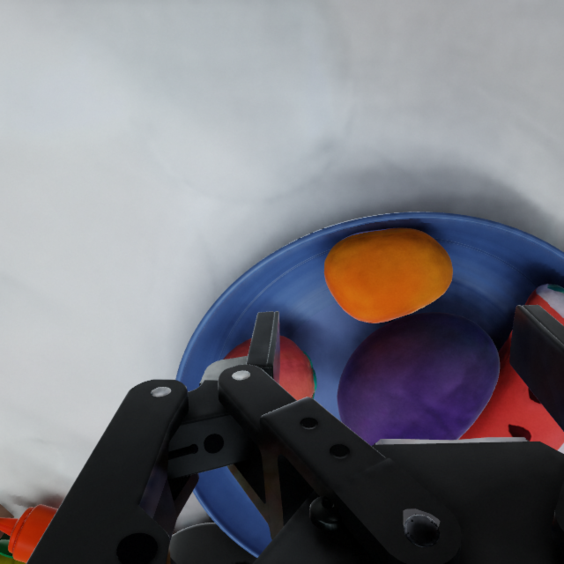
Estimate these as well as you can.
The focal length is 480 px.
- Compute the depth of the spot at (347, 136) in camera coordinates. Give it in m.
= 0.242
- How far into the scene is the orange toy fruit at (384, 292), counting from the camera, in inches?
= 8.4
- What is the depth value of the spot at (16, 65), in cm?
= 23.9
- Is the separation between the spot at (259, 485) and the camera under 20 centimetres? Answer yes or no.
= Yes.
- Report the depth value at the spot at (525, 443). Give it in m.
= 0.093
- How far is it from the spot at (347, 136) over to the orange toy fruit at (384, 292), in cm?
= 8.4
